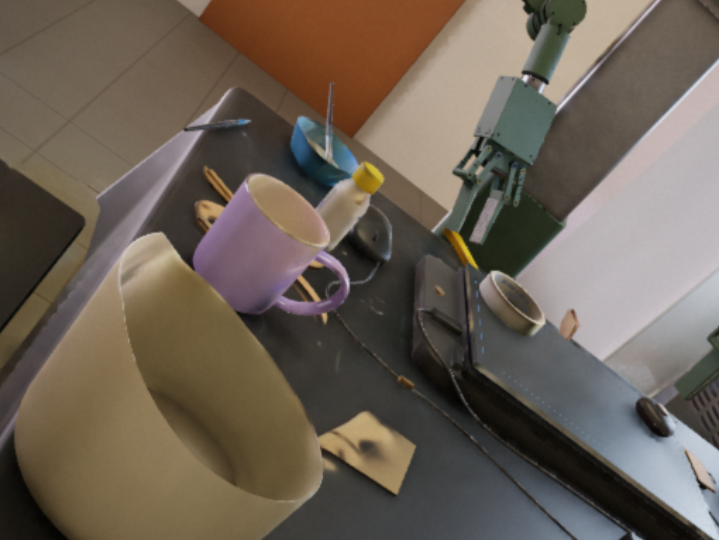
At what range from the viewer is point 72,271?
2015 mm

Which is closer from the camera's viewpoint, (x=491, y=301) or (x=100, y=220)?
(x=491, y=301)

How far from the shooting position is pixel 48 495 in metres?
0.484

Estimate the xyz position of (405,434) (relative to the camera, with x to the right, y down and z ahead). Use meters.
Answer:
(0.041, 0.148, 0.810)

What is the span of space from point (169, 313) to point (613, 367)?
2.025 meters

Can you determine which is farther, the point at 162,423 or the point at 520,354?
the point at 520,354

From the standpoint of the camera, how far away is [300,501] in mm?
499

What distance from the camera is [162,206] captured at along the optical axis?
82.8cm

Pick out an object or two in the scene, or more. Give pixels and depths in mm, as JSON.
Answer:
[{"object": "white tape roll", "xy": [508, 315], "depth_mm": 1041}, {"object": "black laptop", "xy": [606, 447], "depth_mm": 974}, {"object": "tan flat scrap", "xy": [361, 454], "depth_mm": 733}, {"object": "lilac mug", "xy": [240, 237], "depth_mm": 741}]

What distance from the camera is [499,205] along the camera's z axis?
4.256ft

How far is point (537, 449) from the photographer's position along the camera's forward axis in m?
0.945

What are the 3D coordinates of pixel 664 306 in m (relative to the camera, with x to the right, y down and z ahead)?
(0.804, 0.096, 2.368)

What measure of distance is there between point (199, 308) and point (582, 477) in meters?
0.534

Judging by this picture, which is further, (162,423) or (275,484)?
(275,484)

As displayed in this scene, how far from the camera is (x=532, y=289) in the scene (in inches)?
119.54

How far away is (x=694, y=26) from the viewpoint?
126.6 cm

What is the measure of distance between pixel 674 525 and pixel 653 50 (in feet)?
2.203

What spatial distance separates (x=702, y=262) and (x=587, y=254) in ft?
1.862
